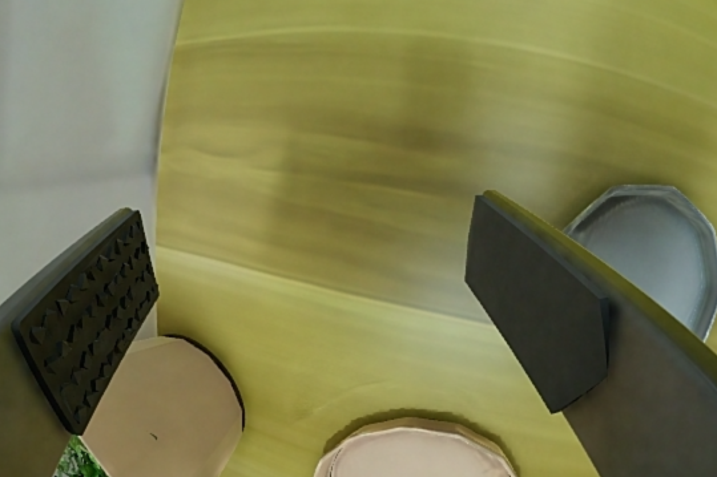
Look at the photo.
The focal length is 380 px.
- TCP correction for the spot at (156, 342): 0.109 meters to the left, then 0.118 meters down
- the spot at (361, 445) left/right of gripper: right
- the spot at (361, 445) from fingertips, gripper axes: 0.028 meters to the right, then 0.168 meters down, then 0.061 meters forward
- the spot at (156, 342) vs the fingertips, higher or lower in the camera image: lower
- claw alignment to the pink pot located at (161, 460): 0.078 meters to the left, then 0.122 meters down
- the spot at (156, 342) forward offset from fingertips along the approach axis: 0.109 meters
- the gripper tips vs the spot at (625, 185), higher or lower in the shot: lower
